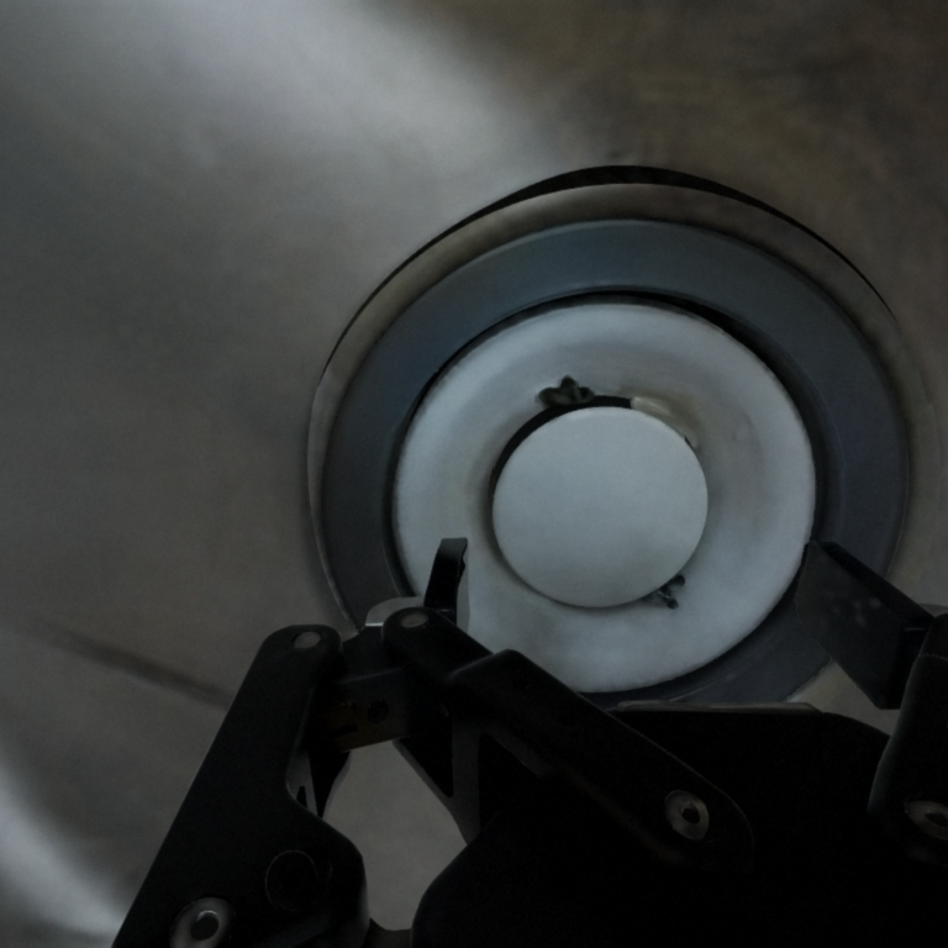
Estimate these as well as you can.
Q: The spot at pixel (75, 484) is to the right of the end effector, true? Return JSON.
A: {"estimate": false}
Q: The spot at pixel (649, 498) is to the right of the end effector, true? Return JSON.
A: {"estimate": true}
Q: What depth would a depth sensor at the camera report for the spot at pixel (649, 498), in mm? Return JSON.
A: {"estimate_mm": 194}
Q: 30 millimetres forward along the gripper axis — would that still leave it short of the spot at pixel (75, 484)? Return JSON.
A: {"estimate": false}
